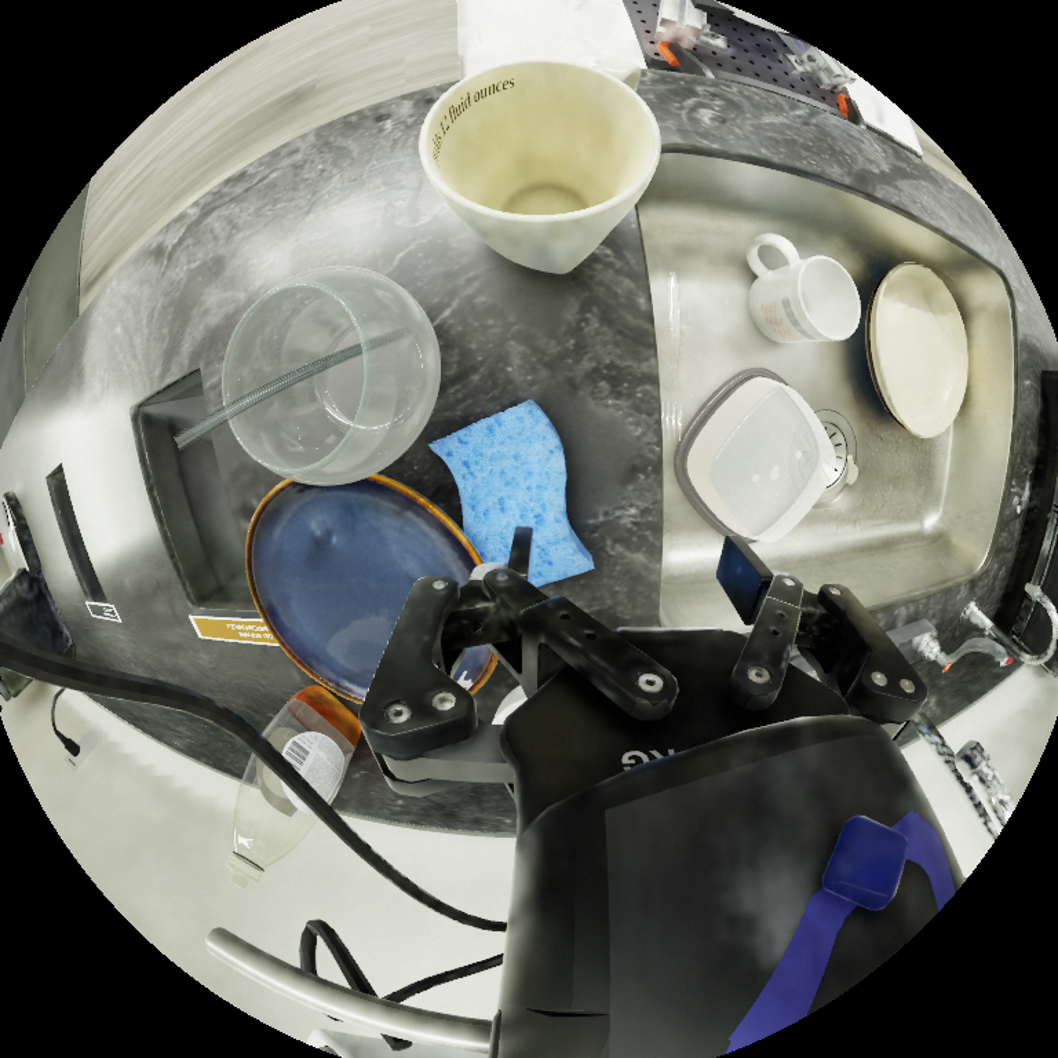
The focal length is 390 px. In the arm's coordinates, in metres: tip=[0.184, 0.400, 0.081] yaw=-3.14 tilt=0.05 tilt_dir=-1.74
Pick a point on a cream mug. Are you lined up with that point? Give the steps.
Cream mug: pixel (593, 138)
Where the gripper would land: (602, 485)
Error right in the image: about -0.016 m
Error up in the image: about 0.203 m
Image right, in the arm's axes = (cos(yaw), sin(yaw)) = (cos(-3.14), sin(-3.14)) = (-1.000, -0.002)
Image up, in the arm's axes = (-sin(yaw), cos(yaw)) = (0.002, -1.000)
Move = error right * image right + error up * image up = -0.016 * (-1.000, -0.002) + 0.203 * (0.002, -1.000) = (0.016, -0.203) m
Goal = tip + move = (0.184, 0.400) + (0.016, -0.203) = (0.200, 0.197) m
Length of the move = sqrt(0.016^2 + (-0.203)^2) = 0.204 m
Lined up (within 0.02 m)? 0.204 >= 0.02, so no
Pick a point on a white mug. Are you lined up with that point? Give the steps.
White mug: pixel (785, 312)
Where the gripper would land: (602, 485)
Error right in the image: about 0.179 m
Error up in the image: about 0.158 m
Image right, in the arm's axes = (cos(yaw), sin(yaw)) = (cos(-3.14), sin(-3.14)) = (-1.000, -0.002)
Image up, in the arm's axes = (-sin(yaw), cos(yaw)) = (0.002, -1.000)
Move = error right * image right + error up * image up = 0.179 * (-1.000, -0.002) + 0.158 * (0.002, -1.000) = (-0.179, -0.158) m
Goal = tip + move = (0.184, 0.400) + (-0.179, -0.158) = (0.005, 0.242) m
Length of the move = sqrt((-0.179)^2 + (-0.158)^2) = 0.239 m
Lined up (within 0.02 m)? 0.239 >= 0.02, so no
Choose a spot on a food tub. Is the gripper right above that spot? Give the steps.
Food tub: pixel (730, 456)
Where the gripper would land: (602, 485)
Error right in the image: about 0.133 m
Error up in the image: about 0.012 m
Image right, in the arm's axes = (cos(yaw), sin(yaw)) = (cos(-3.14), sin(-3.14)) = (-1.000, -0.002)
Image up, in the arm's axes = (-sin(yaw), cos(yaw)) = (0.002, -1.000)
Move = error right * image right + error up * image up = 0.133 * (-1.000, -0.002) + 0.012 * (0.002, -1.000) = (-0.133, -0.012) m
Goal = tip + move = (0.184, 0.400) + (-0.133, -0.012) = (0.051, 0.388) m
Length of the move = sqrt((-0.133)^2 + (-0.012)^2) = 0.134 m
Lined up (within 0.02 m)? 0.134 >= 0.02, so no
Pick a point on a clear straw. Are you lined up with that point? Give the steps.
Clear straw: pixel (273, 386)
Where the gripper would land: (602, 485)
Error right in the image: about -0.173 m
Error up in the image: about 0.074 m
Image right, in the arm's axes = (cos(yaw), sin(yaw)) = (cos(-3.14), sin(-3.14)) = (-1.000, -0.002)
Image up, in the arm's axes = (-sin(yaw), cos(yaw)) = (0.002, -1.000)
Move = error right * image right + error up * image up = -0.173 * (-1.000, -0.002) + 0.074 * (0.002, -1.000) = (0.173, -0.074) m
Goal = tip + move = (0.184, 0.400) + (0.173, -0.074) = (0.357, 0.326) m
Length of the move = sqrt(0.173^2 + (-0.074)^2) = 0.188 m
Lined up (within 0.02 m)? 0.188 >= 0.02, so no
